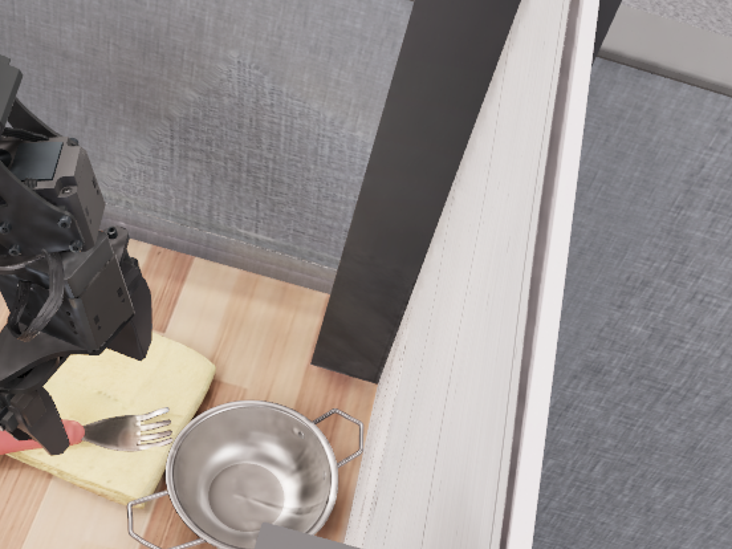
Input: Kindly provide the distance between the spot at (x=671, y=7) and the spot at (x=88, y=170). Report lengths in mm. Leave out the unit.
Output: 1827
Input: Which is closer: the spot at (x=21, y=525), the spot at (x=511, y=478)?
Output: spot at (x=511, y=478)
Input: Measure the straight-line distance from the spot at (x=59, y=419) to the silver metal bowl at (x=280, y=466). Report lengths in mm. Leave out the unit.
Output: 214
